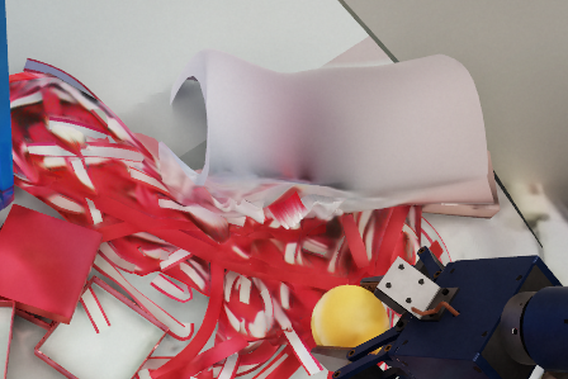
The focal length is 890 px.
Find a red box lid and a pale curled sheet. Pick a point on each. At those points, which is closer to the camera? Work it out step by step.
Red box lid: at (45, 247), depth ≈ 84.0 cm
Pale curled sheet: at (438, 145), depth ≈ 93.6 cm
Compare the depths: 84.0 < 93.6
Answer: red box lid
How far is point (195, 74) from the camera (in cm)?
81.3
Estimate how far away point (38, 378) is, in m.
0.832
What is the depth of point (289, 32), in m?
1.071
